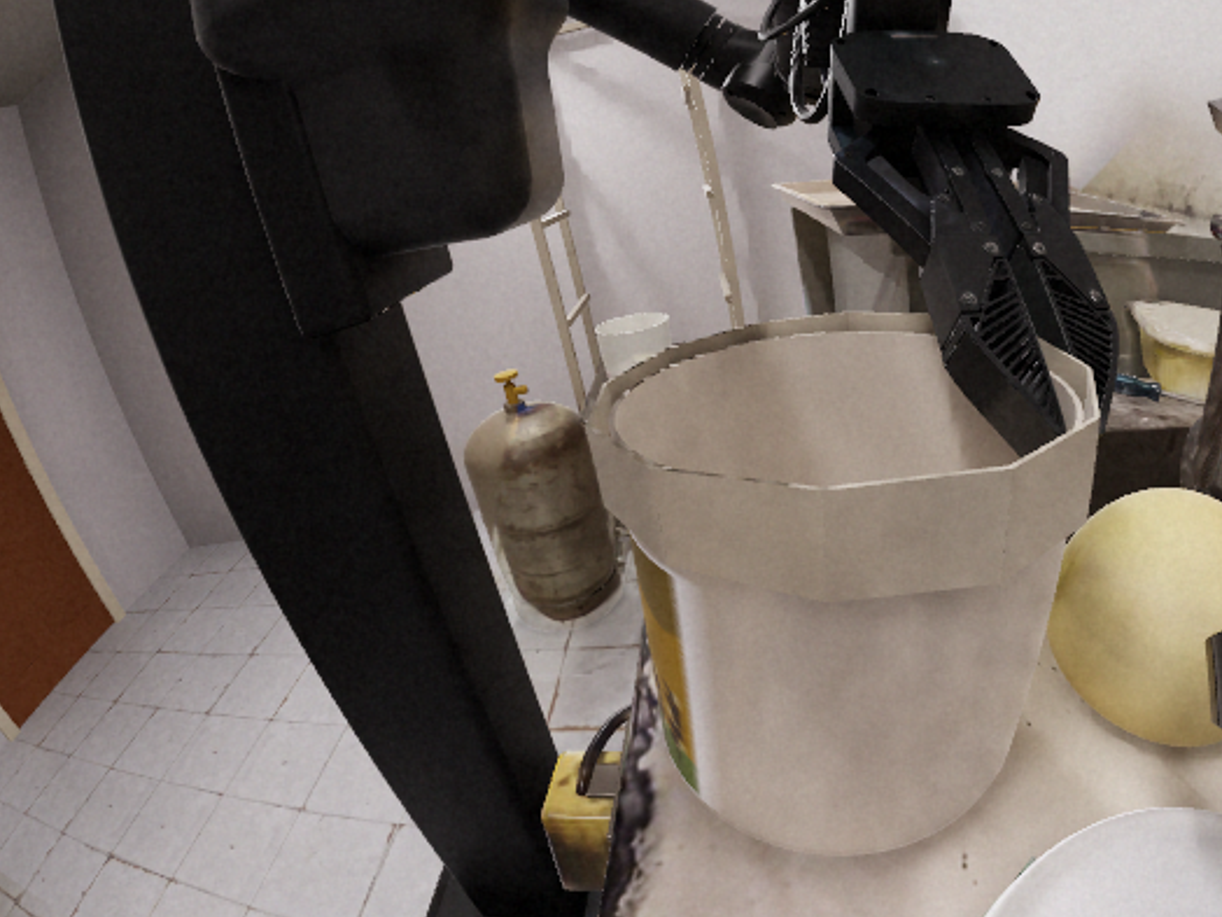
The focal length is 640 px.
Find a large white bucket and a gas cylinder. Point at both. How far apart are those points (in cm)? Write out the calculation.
Large white bucket: pixel (899, 624), depth ≈ 12.9 cm
Gas cylinder: pixel (570, 519), depth ≈ 173.6 cm
Difference across the image ≈ 6.7 cm
Depth difference = 173.6 - 12.9 = 160.7 cm
Distance = √(difference across the image² + depth difference²) = √(6.7² + 160.7²) = 160.8 cm
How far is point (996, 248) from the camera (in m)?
0.156
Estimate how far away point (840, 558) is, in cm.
12.1
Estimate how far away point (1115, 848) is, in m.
0.125
